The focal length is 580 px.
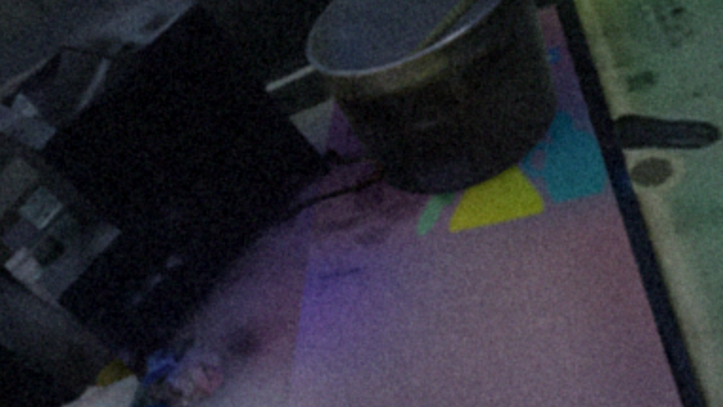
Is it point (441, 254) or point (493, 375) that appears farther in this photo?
point (441, 254)

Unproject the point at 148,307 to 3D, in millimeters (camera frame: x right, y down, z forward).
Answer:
(-141, 69, 371)

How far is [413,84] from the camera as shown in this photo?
12.18 inches

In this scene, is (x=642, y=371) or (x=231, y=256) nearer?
(x=642, y=371)

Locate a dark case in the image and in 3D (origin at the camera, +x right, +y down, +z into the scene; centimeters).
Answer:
[199, 197], at (-10.7, -0.4, 37.5)

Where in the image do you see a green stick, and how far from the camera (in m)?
(455, 17), 0.336 m

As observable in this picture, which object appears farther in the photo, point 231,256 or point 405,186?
point 231,256

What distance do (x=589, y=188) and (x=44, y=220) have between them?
0.325 meters

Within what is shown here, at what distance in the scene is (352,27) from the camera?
1.313ft

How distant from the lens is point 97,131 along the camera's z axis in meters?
0.318

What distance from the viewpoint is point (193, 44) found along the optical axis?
1.132ft

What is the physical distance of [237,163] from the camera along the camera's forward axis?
38.5 centimetres

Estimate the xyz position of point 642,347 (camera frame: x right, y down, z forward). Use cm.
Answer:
(11.7, 6.0, 24.5)

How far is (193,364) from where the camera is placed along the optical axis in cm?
35.3

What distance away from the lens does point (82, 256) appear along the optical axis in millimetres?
348

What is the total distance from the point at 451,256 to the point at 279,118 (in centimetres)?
15.5

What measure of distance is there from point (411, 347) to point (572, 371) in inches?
3.12

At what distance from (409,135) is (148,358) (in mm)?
227

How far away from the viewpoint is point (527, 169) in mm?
339
